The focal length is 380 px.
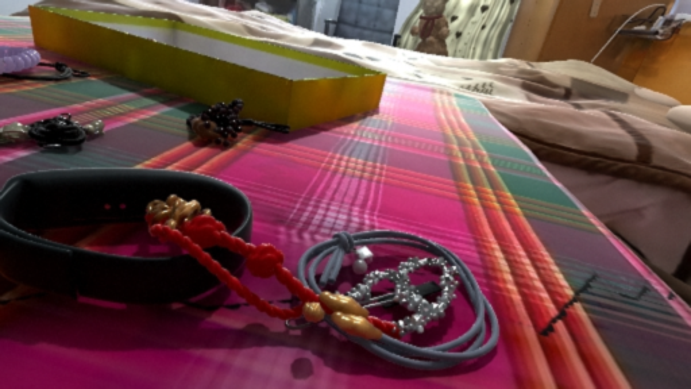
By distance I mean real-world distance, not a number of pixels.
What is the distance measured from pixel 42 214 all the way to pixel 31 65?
0.672 feet

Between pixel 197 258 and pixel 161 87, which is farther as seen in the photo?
pixel 161 87

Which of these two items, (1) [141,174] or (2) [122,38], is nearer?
(1) [141,174]

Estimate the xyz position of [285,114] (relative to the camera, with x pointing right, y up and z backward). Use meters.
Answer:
(-0.038, 0.051, -0.238)

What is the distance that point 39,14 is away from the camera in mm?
325

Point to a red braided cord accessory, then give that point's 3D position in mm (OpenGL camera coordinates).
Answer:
[163, 216], at (-48, -6, -100)

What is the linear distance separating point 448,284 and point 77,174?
113mm

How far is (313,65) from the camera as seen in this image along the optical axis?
389mm

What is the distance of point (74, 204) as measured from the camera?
0.110m

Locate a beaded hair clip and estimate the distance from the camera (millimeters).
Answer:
(412,295), 108 millimeters

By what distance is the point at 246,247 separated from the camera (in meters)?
0.093

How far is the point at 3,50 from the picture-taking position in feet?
0.846

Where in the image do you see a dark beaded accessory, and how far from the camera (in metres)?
[212, 118], 0.212 metres

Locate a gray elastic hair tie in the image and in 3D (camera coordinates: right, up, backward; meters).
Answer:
[325,249], at (-0.006, -0.017, -0.117)

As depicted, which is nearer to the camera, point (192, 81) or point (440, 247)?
point (440, 247)

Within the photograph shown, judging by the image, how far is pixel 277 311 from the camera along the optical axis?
0.091m

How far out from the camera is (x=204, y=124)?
0.197 metres

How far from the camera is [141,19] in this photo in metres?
0.420

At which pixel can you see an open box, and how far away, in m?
[81,34], 0.307 m

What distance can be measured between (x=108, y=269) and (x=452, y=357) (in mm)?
82

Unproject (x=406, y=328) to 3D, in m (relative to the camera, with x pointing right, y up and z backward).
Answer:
(0.015, -0.033, -0.094)

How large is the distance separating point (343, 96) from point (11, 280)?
238 millimetres
